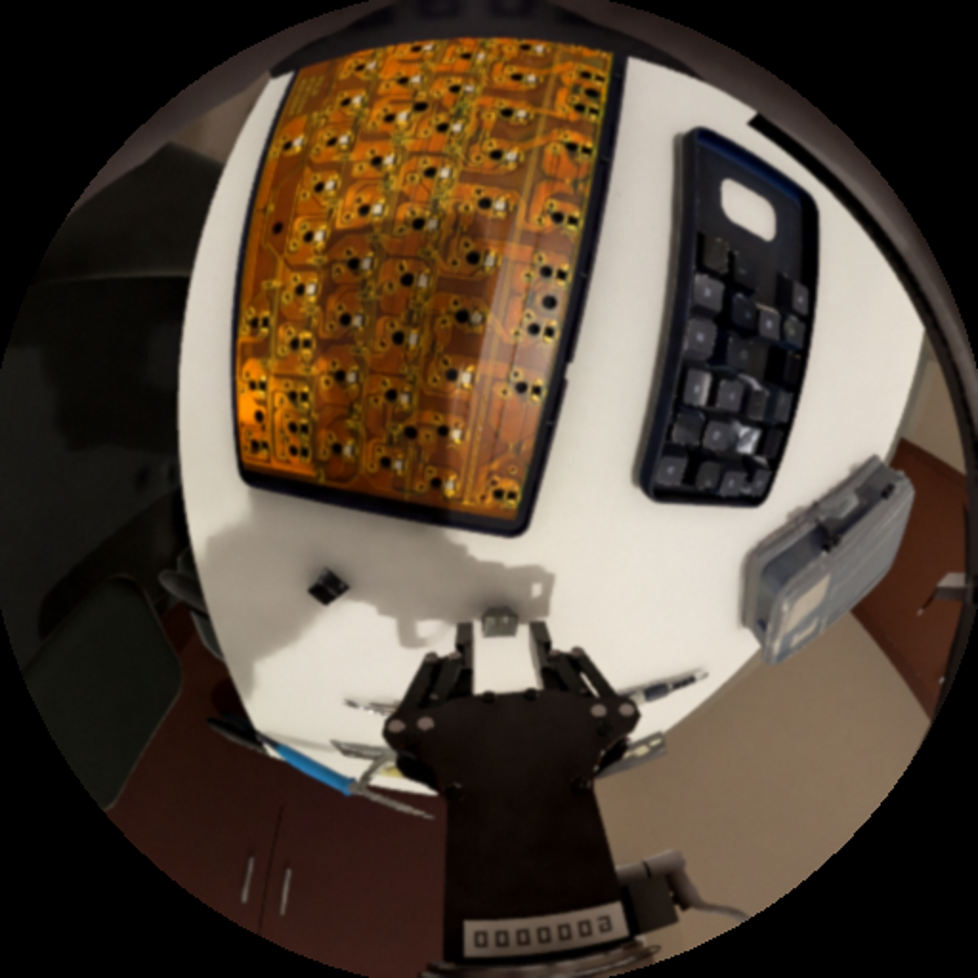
Counting only the direction the gripper points, the point at x=598, y=659 is ahead of the jaw tips by 2.4 cm.
Straight-line range from the fingertips to the point at x=646, y=667: 13.5 cm.
The lateral offset of the point at x=598, y=659 from the gripper fingertips is 6.8 cm right.
The off-center distance of the point at x=644, y=656 from the gripper centerline is 10.5 cm right.
